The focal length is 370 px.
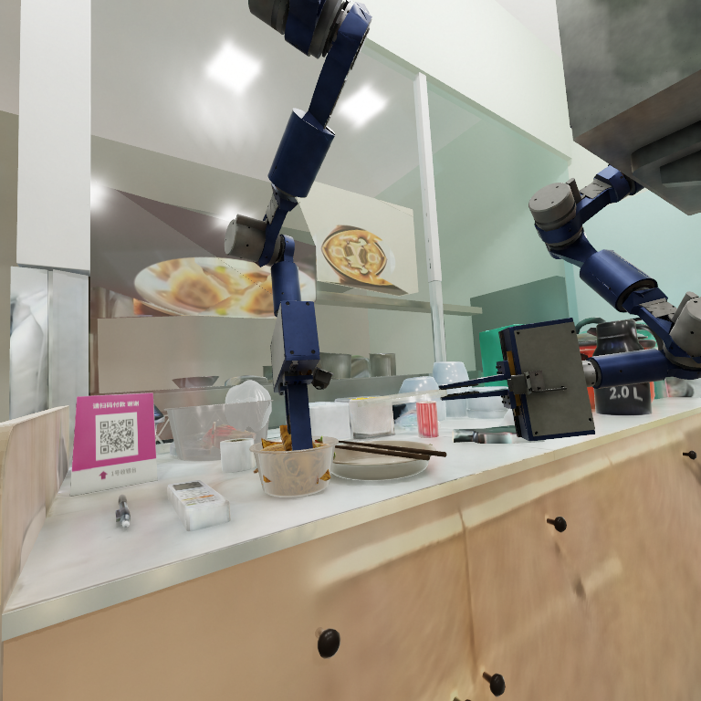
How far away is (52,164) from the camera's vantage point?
0.789 m

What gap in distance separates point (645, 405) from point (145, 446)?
4.161 ft

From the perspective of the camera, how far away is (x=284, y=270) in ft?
1.831

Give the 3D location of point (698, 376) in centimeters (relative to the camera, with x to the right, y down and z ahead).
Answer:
(44.3, 3.3, 46.7)

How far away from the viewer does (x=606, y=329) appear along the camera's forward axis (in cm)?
111.4

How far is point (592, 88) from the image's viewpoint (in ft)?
0.856

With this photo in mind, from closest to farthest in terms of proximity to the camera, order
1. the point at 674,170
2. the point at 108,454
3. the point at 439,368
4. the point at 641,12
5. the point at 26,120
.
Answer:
1. the point at 641,12
2. the point at 674,170
3. the point at 108,454
4. the point at 26,120
5. the point at 439,368

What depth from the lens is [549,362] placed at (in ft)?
1.594

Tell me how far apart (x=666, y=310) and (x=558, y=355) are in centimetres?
16.1

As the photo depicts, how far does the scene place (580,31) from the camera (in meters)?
0.268

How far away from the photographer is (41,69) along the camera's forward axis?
79.5 cm

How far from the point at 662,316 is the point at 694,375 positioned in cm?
8.3

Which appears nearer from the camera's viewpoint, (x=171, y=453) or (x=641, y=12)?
(x=641, y=12)

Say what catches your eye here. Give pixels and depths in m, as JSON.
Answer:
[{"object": "white air conditioner remote", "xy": [210, 506], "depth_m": 0.395}, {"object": "purple qr code stand", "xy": [130, 430], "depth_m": 0.622}]

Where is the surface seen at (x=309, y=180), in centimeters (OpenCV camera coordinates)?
(-5.5, -23.0, 49.5)

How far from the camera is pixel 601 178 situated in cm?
59.6

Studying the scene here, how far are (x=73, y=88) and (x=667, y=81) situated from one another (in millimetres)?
1097

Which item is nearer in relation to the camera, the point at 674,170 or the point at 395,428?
the point at 674,170
